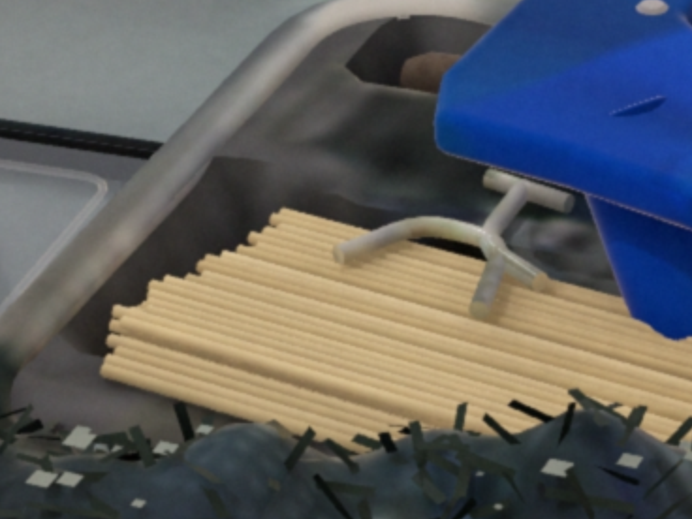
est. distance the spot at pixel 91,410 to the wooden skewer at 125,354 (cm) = 2
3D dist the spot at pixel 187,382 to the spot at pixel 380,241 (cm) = 7
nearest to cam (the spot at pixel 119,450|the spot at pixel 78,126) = spot at pixel 119,450
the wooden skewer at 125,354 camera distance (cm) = 76
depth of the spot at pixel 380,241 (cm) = 79
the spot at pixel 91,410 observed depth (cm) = 74
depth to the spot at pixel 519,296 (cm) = 78
